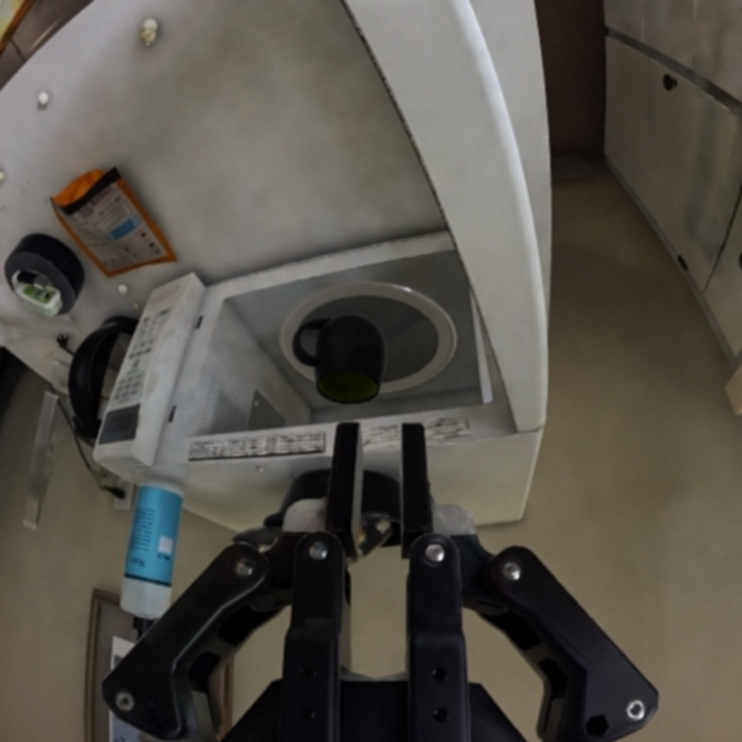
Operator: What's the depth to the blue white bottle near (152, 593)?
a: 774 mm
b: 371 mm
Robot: b
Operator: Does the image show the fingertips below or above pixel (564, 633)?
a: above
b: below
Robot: a
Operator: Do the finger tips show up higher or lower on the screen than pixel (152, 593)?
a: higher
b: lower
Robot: a
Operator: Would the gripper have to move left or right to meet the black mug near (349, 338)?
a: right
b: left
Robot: b
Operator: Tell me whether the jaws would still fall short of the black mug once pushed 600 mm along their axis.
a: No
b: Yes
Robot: a
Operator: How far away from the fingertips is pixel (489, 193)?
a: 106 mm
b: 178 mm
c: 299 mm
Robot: a
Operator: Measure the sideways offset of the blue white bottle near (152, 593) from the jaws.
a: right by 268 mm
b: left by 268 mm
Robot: b
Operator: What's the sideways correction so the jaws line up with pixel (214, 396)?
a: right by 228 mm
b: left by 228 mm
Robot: b
